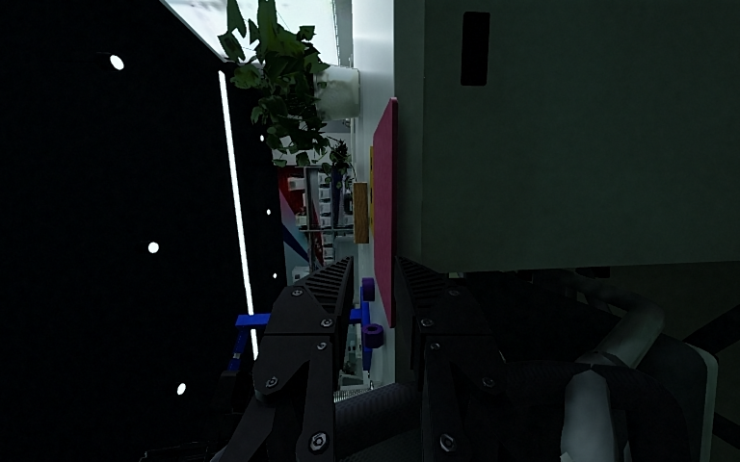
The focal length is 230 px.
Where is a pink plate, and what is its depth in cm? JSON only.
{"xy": [391, 143], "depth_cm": 15.6}
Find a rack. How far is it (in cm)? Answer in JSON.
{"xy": [363, 226], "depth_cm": 49.3}
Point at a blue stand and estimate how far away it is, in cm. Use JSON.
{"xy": [251, 322], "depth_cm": 56.1}
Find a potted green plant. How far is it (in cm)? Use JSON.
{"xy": [285, 59], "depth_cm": 57.8}
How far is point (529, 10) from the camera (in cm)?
19.5
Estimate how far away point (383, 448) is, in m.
0.217
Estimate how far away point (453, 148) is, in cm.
20.6
